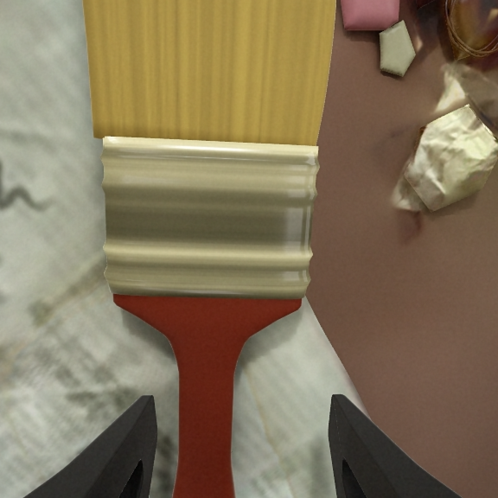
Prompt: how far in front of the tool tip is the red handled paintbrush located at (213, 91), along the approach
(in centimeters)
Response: 2.2 centimeters or so.

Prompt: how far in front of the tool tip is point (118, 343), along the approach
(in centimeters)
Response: 2.1 centimeters or so.

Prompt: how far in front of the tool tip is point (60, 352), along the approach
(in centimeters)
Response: 2.1 centimeters or so.

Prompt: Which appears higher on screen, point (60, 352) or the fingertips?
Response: Point (60, 352) is higher in the picture.

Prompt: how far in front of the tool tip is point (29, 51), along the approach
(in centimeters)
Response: 3.8 centimeters or so.

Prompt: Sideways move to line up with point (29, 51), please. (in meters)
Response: Roughly 0.056 meters left for point (29, 51).

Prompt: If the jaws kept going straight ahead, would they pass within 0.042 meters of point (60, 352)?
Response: no

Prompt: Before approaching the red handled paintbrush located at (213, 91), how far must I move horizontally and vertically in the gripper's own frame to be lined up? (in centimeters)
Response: It's 0.7 centimeters left and 7.7 centimeters up.

